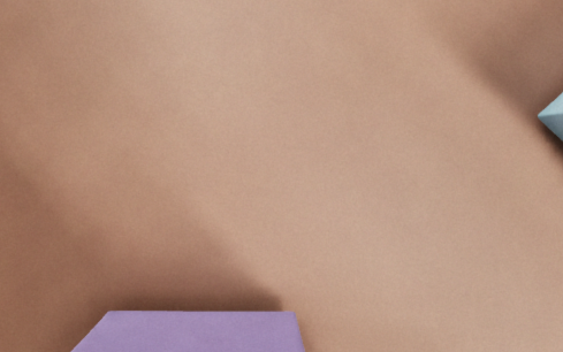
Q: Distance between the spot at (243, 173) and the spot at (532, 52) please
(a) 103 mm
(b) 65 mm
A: a
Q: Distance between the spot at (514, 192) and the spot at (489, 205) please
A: 9 mm.
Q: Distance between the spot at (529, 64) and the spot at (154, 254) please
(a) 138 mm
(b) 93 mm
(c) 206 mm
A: a
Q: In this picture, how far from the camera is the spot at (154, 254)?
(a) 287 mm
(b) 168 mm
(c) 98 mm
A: b
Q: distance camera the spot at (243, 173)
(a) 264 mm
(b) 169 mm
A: b
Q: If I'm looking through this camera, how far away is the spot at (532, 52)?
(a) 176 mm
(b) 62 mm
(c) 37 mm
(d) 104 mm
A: a
